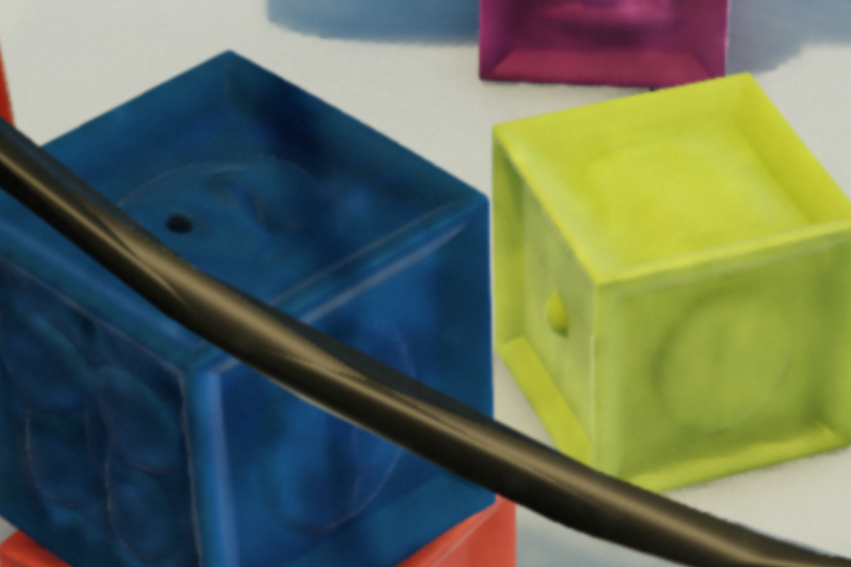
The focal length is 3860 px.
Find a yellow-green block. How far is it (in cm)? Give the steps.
Pixel: (748, 360)
Edge pixels: (641, 93), (720, 479)
Span in the image = sqrt((720 - 641)^2 + (479 - 93)^2) = 394 px
Actual span: about 7.6 cm
Distance = focal length * actual span / span in the image = 3860 * 7.6 / 394 = 74.5 cm
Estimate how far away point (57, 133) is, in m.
0.828
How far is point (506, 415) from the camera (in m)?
0.749
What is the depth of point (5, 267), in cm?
52.7
